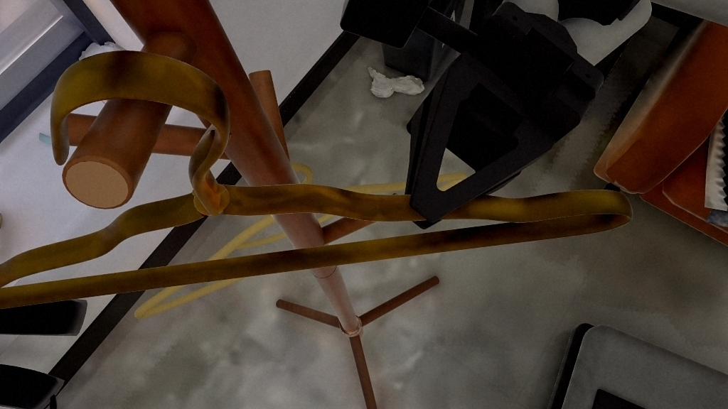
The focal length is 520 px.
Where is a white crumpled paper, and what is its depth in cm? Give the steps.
Location: (407, 82)
Edges: (371, 81), (421, 91)
Apparent size = sqrt((421 - 371)^2 + (91 - 81)^2) = 51 px
Actual size: about 14.7 cm
Distance from the camera = focal length * actual size / apparent size = 520 * 14.7 / 51 = 149.9 cm
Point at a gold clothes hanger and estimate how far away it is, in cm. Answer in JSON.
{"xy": [129, 65], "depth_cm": 13.6}
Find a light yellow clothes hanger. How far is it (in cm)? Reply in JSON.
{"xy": [139, 314], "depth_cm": 55.5}
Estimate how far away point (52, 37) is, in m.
1.099
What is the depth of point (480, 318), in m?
1.271
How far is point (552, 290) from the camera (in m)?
1.285
